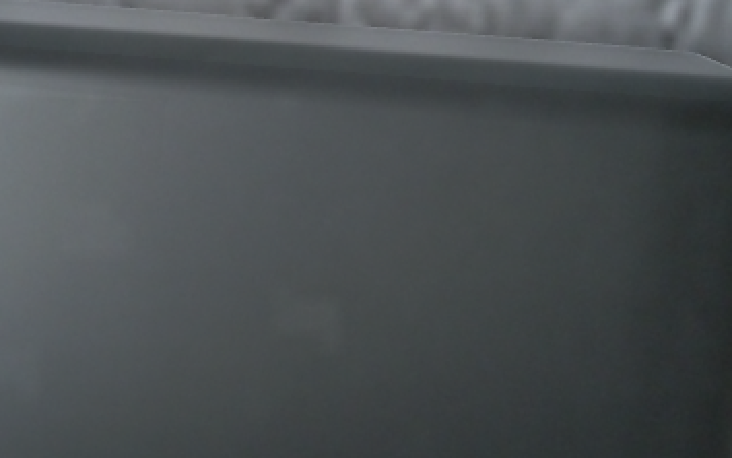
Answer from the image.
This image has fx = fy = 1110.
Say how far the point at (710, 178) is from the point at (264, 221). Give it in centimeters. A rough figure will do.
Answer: 3 cm
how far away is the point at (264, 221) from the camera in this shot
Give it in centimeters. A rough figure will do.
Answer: 7 cm
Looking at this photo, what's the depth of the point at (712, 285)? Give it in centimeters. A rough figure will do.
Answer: 7 cm
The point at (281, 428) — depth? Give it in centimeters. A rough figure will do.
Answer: 7 cm
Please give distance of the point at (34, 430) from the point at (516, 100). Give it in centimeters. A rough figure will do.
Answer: 4 cm
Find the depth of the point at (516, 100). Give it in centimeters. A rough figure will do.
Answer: 7 cm
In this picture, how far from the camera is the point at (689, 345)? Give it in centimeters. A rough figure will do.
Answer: 7 cm
